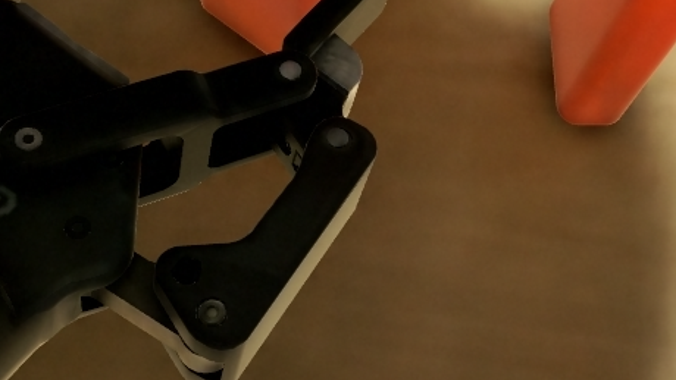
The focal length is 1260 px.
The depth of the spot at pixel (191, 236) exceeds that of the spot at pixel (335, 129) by 9.2 centimeters.
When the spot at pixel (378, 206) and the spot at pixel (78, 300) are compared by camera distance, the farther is the spot at pixel (378, 206).
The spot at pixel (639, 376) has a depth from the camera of 35.4 centimeters.
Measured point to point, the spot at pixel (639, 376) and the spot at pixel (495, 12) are 11.8 centimeters apart.
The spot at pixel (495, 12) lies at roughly 38.7 centimeters from the camera.
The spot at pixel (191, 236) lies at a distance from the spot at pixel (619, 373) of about 12.6 centimeters.
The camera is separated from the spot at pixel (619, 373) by 35.4 centimeters.
